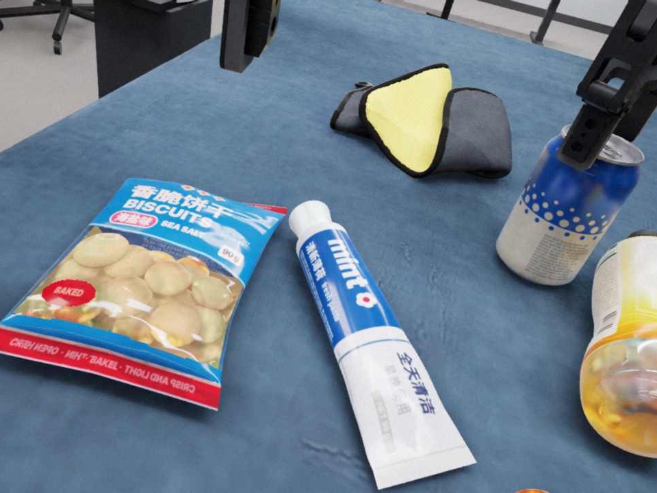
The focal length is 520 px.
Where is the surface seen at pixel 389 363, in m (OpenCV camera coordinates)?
(0.033, 0.063, 0.284)

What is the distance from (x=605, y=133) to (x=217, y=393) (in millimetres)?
272

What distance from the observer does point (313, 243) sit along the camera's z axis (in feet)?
1.12

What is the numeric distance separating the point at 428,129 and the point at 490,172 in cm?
7.8

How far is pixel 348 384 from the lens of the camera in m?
0.28

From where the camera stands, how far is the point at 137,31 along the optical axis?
2.691 feet

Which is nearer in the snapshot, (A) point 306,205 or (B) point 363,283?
(B) point 363,283

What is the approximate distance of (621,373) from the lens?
0.915 feet

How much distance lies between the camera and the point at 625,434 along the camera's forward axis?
0.28m

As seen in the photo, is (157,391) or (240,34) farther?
(157,391)

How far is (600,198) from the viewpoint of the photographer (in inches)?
14.18

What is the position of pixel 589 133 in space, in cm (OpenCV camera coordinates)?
(15.8, -6.8, 32.2)

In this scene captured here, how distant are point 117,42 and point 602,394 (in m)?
0.85

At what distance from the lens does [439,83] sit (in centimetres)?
57.4

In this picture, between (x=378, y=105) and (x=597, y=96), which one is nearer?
(x=597, y=96)

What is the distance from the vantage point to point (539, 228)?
1.271 feet

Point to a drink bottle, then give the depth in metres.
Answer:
(642,322), 0.303 metres

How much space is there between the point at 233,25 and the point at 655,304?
0.30 m
